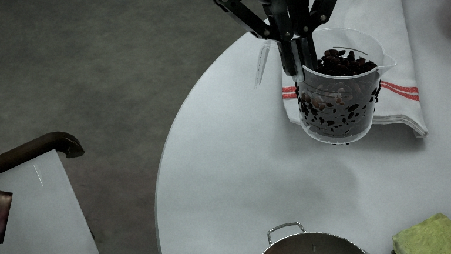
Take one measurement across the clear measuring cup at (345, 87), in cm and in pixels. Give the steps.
True span: about 7.0 cm
Edge pixels: (304, 75), (375, 96)
Apparent span = sqrt((375 - 304)^2 + (96 - 75)^2) = 74 px
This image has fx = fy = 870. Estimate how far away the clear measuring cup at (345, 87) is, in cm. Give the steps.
Depth = focal length * true span / apparent span = 870 * 7.0 / 74 = 82.3 cm
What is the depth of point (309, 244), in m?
0.704
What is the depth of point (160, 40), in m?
2.451
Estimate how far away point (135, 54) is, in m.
2.401
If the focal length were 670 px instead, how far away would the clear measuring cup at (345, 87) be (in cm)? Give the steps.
Depth = focal length * true span / apparent span = 670 * 7.0 / 74 = 63.4 cm
